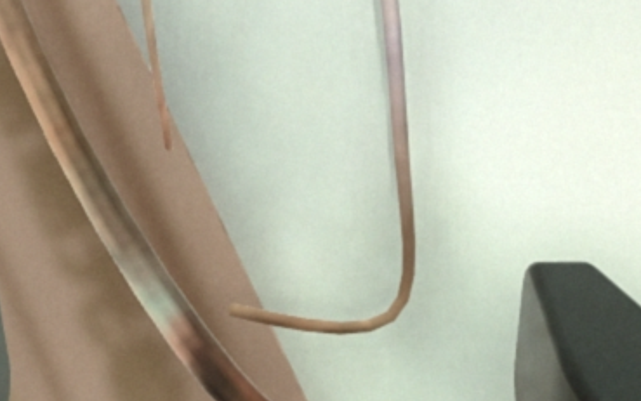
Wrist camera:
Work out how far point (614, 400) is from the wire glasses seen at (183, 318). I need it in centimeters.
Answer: 6.8
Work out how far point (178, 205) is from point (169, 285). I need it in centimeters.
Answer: 1.0
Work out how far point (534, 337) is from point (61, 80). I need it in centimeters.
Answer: 7.3
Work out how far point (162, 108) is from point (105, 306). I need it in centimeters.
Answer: 2.6
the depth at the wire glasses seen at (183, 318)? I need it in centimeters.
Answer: 12.9
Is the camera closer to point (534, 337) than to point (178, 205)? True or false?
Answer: true
